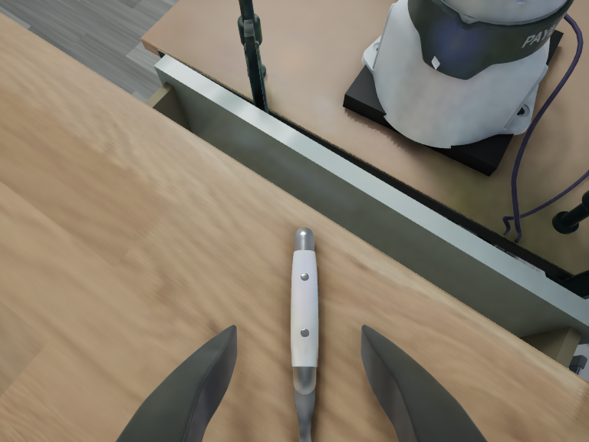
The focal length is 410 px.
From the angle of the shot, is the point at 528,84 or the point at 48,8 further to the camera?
the point at 48,8

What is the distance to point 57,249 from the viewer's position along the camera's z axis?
0.244 meters

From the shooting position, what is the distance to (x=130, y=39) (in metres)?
1.493

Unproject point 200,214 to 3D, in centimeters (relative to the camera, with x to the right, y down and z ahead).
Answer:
(-5.7, -0.4, 25.2)

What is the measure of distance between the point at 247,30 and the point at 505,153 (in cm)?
28.6

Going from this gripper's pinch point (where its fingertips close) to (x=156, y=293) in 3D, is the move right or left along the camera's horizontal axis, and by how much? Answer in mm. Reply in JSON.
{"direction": "left", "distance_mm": 80}

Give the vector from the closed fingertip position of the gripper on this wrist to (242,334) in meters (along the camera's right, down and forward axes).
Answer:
(-0.030, 0.003, 0.020)

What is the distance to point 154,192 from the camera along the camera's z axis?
25.8cm

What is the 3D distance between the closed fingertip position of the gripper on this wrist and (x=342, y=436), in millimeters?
54

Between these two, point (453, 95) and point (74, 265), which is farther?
point (453, 95)

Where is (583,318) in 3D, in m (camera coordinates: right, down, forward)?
(0.220, 0.074, 0.314)

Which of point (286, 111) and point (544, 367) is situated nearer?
point (544, 367)

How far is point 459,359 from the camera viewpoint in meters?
0.220

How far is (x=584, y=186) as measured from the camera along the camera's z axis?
0.412m

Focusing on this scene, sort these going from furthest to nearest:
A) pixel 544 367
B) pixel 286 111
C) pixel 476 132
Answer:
1. pixel 286 111
2. pixel 476 132
3. pixel 544 367

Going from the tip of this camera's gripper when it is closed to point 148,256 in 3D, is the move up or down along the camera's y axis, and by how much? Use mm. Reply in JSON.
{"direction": "up", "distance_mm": 38}

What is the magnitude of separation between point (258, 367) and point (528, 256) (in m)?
0.301

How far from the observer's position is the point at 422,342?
22.4 centimetres

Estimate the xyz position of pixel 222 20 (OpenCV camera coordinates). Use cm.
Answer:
(-8.9, -24.7, 50.7)

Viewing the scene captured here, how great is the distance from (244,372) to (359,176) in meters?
0.202

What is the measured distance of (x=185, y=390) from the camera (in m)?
0.143

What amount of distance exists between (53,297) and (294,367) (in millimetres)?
142

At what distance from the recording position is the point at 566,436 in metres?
0.207

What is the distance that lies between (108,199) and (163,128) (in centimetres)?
5.9

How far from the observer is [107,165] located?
265 mm

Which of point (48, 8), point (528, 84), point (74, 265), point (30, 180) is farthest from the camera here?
point (48, 8)

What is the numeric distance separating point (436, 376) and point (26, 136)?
0.292 metres
